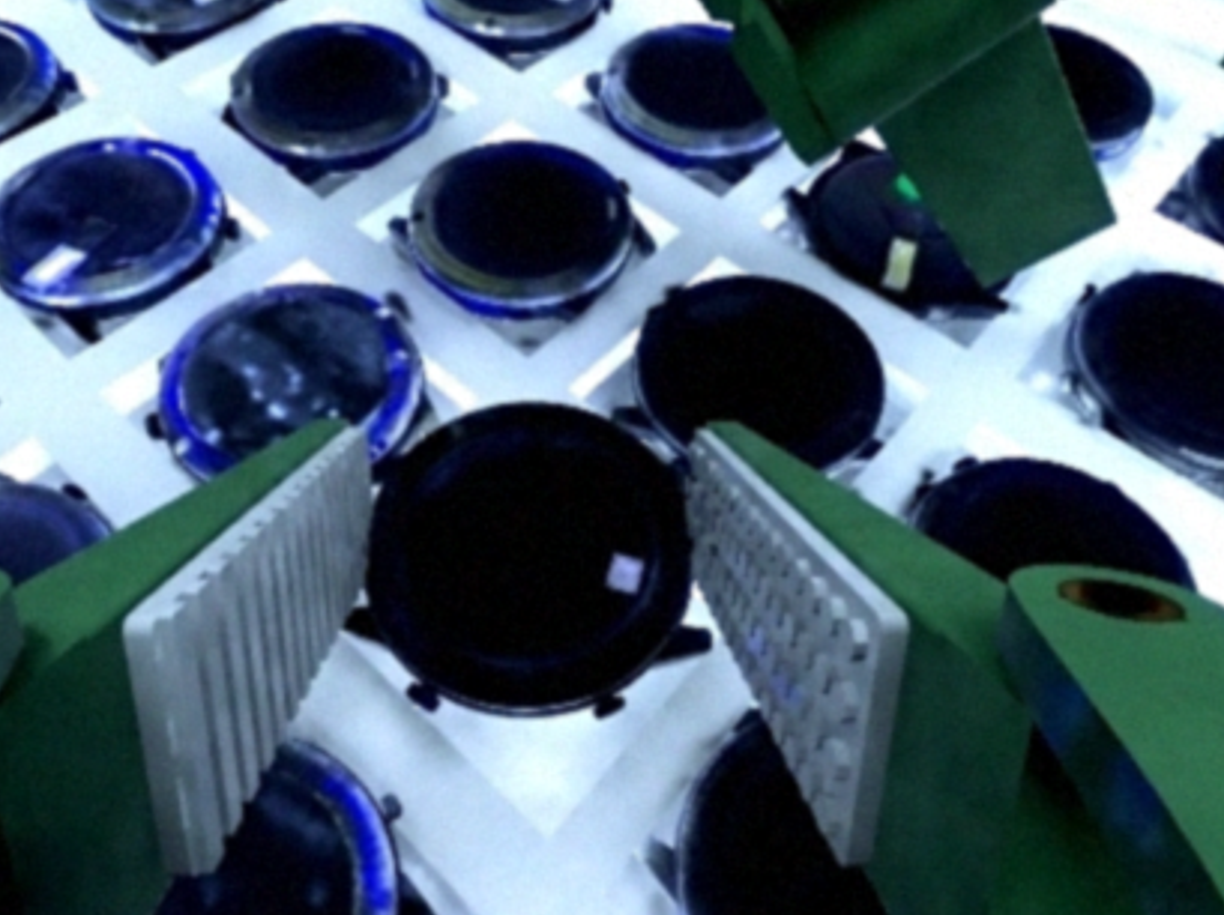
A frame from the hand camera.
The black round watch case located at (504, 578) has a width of 47 millimeters.
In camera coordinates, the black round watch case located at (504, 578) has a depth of 114 millimeters.
